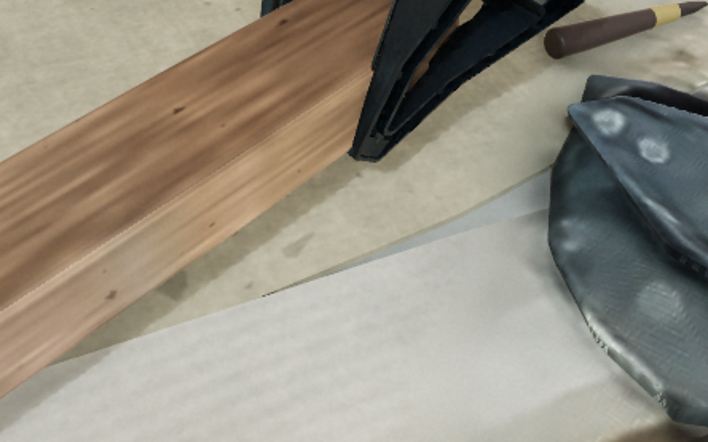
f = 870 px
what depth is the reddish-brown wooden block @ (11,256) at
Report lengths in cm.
19.6 centimeters or so.
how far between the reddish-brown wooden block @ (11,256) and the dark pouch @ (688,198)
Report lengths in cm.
Roughly 20.1 centimeters.
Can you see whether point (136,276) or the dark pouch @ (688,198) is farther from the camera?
Farther: the dark pouch @ (688,198)
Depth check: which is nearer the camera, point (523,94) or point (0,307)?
Going with point (0,307).
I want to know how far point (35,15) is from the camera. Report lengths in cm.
Estimated at 35.9 centimeters.
